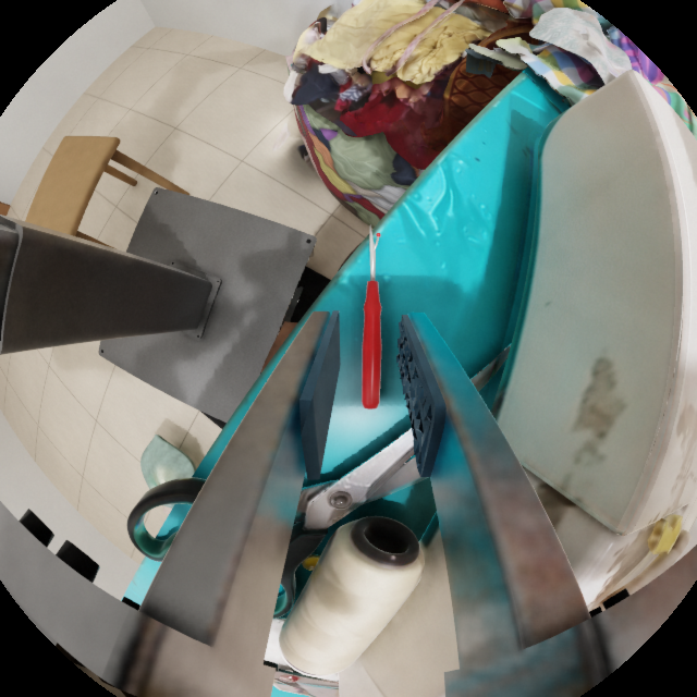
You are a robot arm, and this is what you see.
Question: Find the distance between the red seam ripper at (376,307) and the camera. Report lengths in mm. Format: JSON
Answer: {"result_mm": 118}

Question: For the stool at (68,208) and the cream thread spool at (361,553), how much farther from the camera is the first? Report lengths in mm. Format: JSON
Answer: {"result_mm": 345}

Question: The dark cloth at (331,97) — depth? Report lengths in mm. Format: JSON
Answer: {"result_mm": 530}

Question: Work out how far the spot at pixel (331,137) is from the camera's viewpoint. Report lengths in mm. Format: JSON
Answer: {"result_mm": 621}

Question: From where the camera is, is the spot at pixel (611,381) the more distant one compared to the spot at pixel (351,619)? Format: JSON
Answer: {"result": false}

